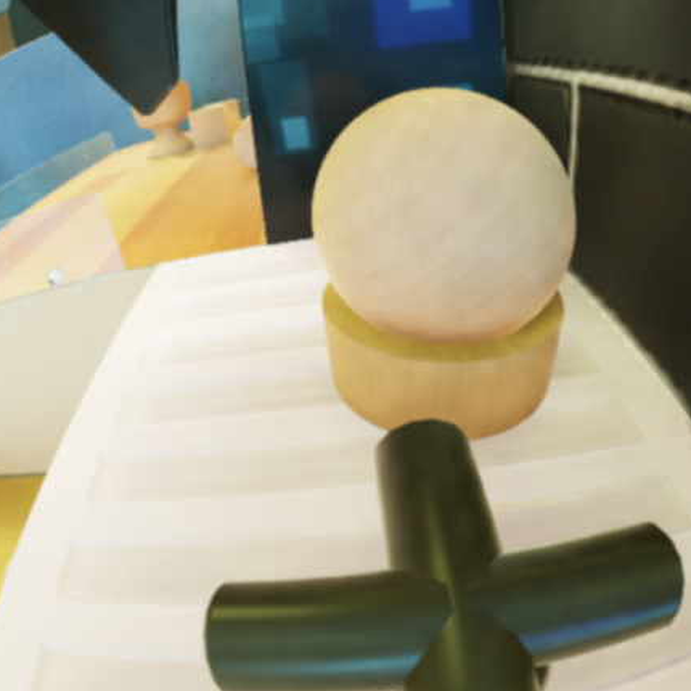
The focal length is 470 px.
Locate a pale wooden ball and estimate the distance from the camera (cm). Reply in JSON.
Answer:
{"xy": [486, 253], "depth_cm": 5.3}

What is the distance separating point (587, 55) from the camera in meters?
0.080

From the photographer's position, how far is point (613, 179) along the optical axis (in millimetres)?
84

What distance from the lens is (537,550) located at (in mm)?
28

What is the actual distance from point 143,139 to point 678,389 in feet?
2.015

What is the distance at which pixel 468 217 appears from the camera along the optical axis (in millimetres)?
52

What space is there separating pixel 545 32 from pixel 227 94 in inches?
20.05

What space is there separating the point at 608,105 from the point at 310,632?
103mm

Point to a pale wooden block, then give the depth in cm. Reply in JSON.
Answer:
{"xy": [212, 126], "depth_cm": 32.4}

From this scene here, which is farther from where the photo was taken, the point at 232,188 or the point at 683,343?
the point at 232,188

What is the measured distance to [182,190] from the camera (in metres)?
0.226

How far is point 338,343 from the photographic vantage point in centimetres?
7.3

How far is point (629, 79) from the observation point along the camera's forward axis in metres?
0.069

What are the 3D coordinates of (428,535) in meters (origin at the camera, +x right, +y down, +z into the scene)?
(0.006, 0.013, 0.030)

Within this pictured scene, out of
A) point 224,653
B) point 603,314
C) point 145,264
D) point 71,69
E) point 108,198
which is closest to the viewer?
point 224,653

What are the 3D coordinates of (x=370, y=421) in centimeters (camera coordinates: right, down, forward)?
(0.4, 1.2, 7.5)

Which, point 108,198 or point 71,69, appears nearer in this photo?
point 108,198

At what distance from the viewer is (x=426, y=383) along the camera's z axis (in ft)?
0.212

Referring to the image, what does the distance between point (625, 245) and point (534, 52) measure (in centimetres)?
6.1
